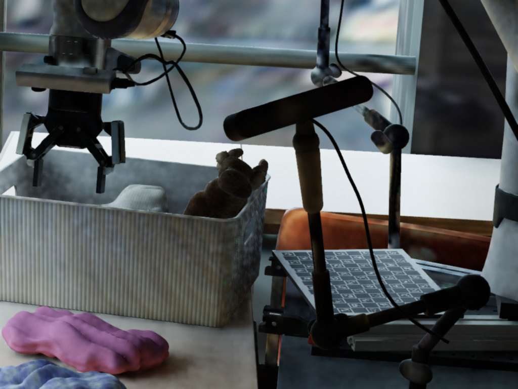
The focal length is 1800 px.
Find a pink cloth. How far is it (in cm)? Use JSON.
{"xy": [49, 327], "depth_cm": 234.6}
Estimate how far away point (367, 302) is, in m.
2.432
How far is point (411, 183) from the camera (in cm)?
337.9
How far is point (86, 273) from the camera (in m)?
2.519
